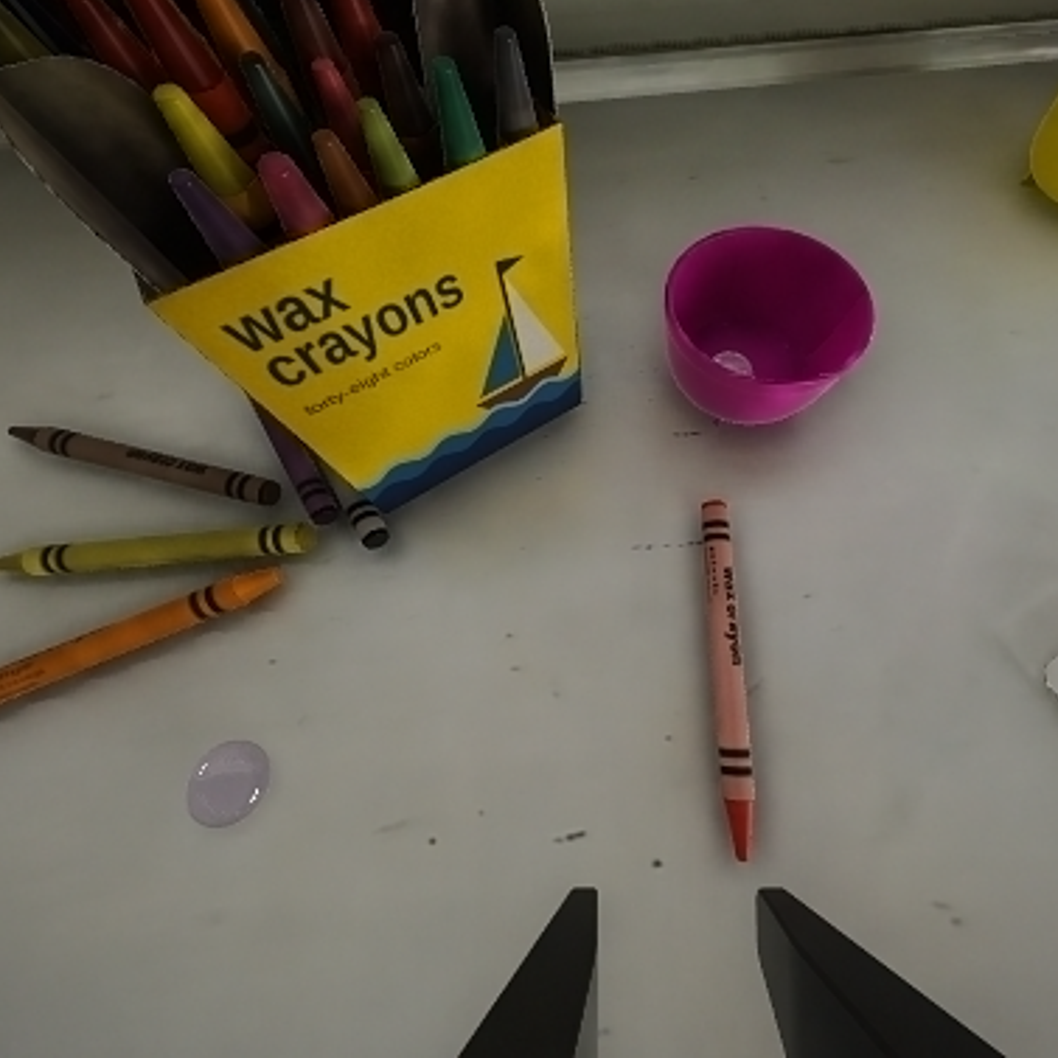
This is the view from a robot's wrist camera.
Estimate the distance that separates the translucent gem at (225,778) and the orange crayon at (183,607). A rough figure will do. about 0.05 m
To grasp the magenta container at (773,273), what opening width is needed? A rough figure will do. about 0.06 m
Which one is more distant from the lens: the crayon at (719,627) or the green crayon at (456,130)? the crayon
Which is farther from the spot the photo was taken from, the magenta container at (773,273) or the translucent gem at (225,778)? the magenta container
